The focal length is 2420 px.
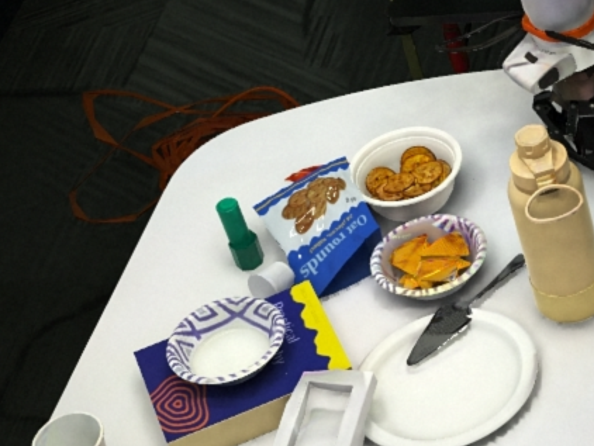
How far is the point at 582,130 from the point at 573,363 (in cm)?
42.4

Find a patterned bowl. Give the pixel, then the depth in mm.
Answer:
[242, 349], 3013 mm

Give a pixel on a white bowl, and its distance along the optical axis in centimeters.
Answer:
(431, 138), 321.6 centimeters

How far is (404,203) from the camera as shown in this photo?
10.227 ft

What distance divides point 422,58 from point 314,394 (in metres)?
1.83

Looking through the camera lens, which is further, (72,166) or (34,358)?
(72,166)

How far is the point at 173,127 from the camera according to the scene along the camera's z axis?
4711 millimetres

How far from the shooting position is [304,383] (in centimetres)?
292.8

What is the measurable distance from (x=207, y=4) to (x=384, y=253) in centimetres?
197.6

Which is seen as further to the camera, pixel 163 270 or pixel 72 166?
pixel 72 166

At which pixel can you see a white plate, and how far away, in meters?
(479, 367), 2.943 meters

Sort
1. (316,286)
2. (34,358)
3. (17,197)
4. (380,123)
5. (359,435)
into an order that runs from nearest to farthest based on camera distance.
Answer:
1. (359,435)
2. (316,286)
3. (380,123)
4. (34,358)
5. (17,197)

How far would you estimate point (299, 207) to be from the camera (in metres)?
3.17

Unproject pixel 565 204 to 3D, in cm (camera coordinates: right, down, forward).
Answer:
(31.5, -2.1, 283.9)

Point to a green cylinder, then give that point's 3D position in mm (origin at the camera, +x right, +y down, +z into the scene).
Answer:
[249,256], at (-62, 44, 3174)

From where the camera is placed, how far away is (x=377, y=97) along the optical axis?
3.40 metres

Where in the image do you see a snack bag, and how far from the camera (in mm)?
[320, 207], 3158 mm

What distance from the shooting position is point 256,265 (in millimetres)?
3189

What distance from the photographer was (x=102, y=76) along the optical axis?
4.90 metres

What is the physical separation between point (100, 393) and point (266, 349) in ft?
0.78

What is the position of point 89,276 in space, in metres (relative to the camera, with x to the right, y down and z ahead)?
(-0.381, 0.098, 4.440)

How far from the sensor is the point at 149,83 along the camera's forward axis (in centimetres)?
483.9
